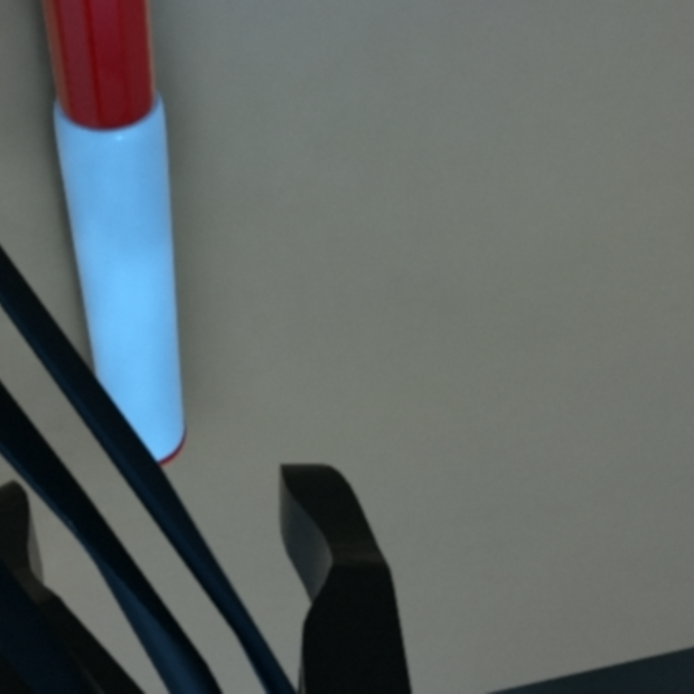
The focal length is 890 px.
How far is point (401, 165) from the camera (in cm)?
17.7
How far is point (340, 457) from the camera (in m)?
0.263
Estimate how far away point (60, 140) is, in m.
0.139
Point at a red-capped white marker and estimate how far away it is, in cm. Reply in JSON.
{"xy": [145, 360], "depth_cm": 17.5}
